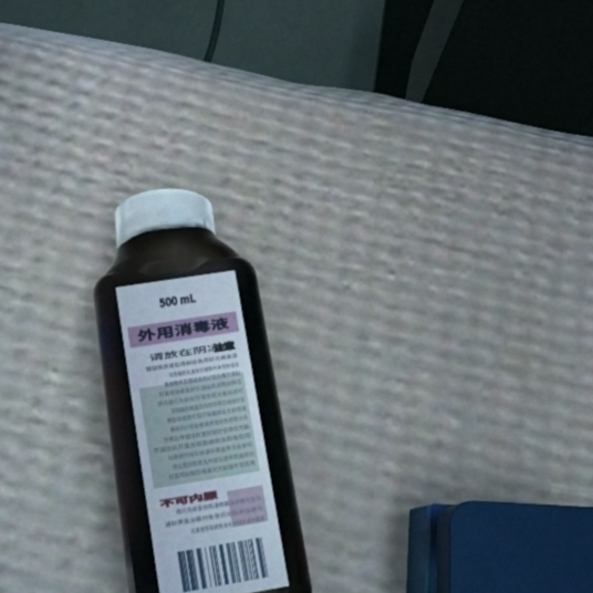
Operator: Give the depth of the blue block @ column 479, row 576 relative to the camera. Report lengths in m. Round it.
Robot: 0.29 meters
Operator: In the actual world, the blue block @ column 479, row 576 is how far from the brown bottle @ column 227, row 481? Report lengths in m. Round it.
Robot: 0.09 meters
Operator: How far do you reckon point column 553, row 558 is from point column 209, row 340? Report lengths in m. Round it.
Robot: 0.14 meters
Operator: i need the depth for the brown bottle @ column 227, row 481
Report lengths in m. Round it.
Robot: 0.29 meters
